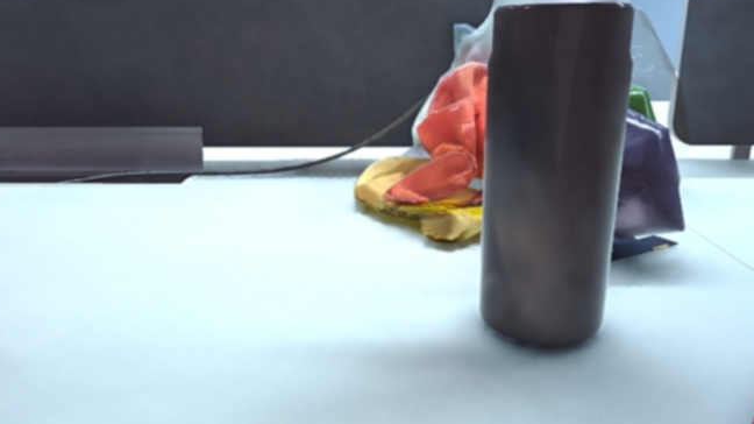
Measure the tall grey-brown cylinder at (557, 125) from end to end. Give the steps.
Physical span ≈ 17.6 cm
Opposite edges: (549, 344), (562, 2)
Span in the image = sqrt((562 - 549)^2 + (344 - 2)^2) = 342 px
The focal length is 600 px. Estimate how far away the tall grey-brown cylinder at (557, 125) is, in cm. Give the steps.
Distance = focal length * physical span / span in the image = 600 * 17.6 / 342 = 30.9 cm
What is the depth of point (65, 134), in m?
0.781
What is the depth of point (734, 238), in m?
0.498
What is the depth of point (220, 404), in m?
0.280
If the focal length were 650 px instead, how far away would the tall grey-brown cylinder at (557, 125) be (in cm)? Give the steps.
Distance = focal length * physical span / span in the image = 650 * 17.6 / 342 = 33.5 cm
